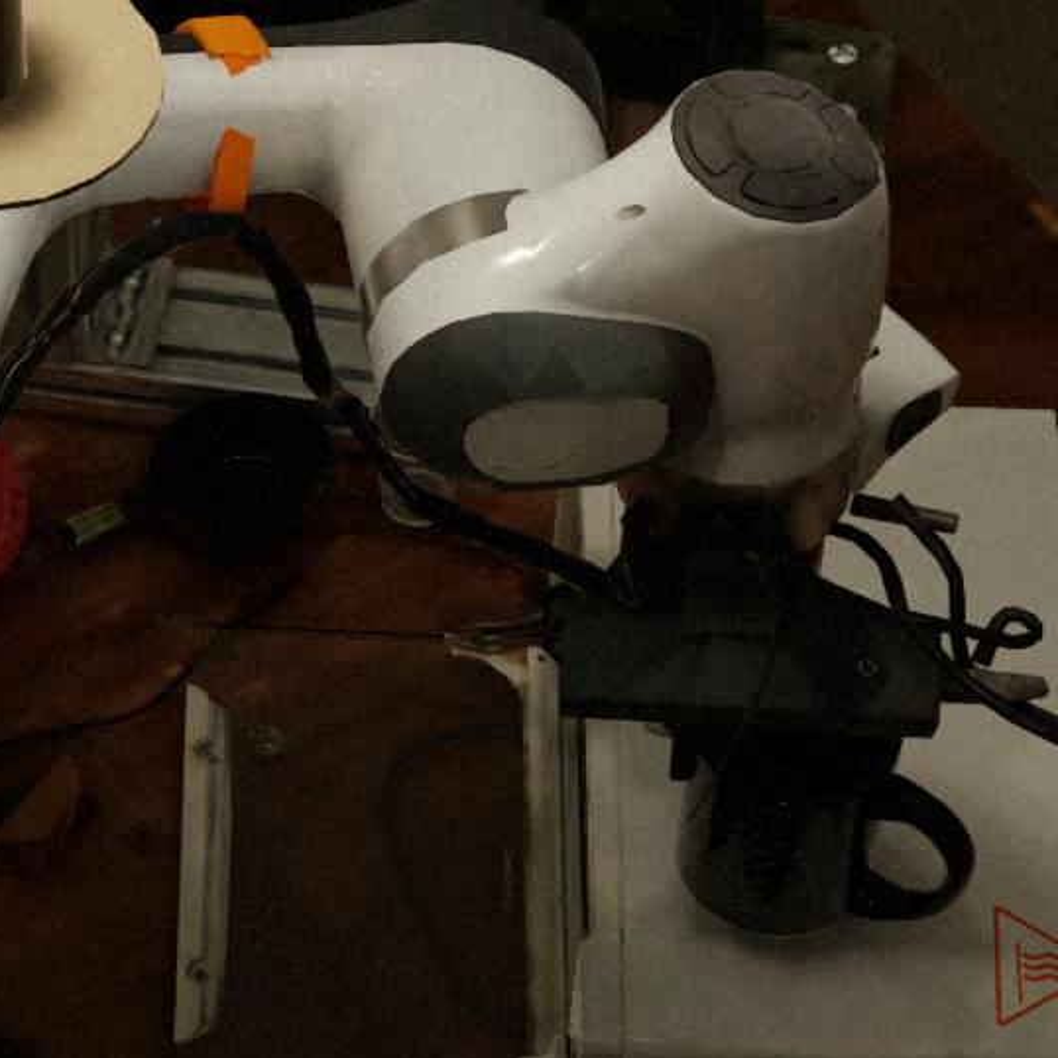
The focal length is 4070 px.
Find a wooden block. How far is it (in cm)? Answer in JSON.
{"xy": [32, 832], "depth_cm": 192.1}
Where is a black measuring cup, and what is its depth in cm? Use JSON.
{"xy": [233, 459], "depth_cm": 208.6}
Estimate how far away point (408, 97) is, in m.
1.390
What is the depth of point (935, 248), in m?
2.192
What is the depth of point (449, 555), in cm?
205.6
